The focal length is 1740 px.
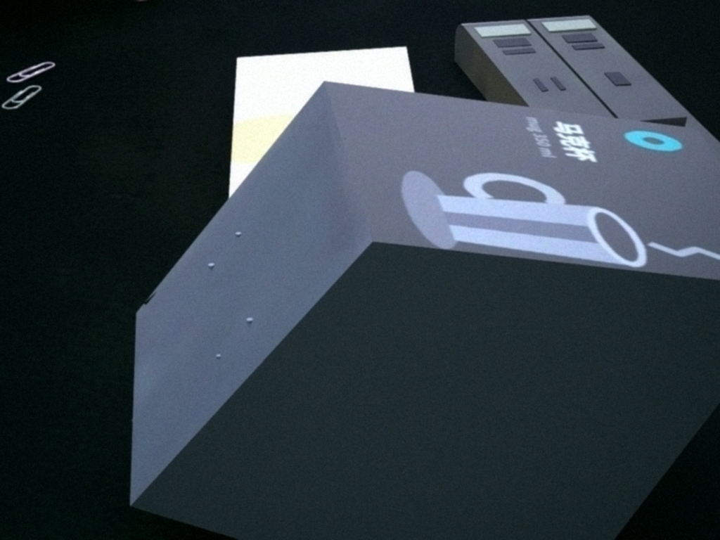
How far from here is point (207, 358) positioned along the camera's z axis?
41.4cm

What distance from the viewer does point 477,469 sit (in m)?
0.400

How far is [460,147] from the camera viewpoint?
0.433 metres

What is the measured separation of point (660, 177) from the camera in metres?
0.437

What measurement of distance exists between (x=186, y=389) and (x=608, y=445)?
0.100 meters

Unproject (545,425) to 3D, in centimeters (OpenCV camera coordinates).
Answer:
(4.2, 3.5, 39.6)

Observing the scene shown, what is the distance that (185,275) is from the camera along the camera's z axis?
46.7 cm

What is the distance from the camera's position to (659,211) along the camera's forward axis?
0.414m

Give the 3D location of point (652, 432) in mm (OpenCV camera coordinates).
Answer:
(67, 37, 398)

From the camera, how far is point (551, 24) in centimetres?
76.8

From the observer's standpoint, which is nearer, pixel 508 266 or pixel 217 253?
pixel 508 266

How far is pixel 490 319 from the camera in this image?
0.382m

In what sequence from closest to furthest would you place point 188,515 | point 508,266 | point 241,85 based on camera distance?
point 508,266 → point 188,515 → point 241,85

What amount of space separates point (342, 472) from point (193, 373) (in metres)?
0.046

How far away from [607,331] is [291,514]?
84mm

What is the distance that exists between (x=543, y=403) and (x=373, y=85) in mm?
329

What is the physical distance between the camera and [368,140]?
16.81 inches

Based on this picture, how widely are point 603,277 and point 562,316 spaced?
1.3 centimetres

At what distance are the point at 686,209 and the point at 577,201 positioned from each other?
0.028 metres

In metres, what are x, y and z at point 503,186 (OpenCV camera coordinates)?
(0.034, -0.020, 0.413)

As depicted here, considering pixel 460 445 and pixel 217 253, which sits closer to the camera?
pixel 460 445

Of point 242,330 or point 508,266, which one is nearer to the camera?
point 508,266

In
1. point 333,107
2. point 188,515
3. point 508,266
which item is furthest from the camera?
point 333,107
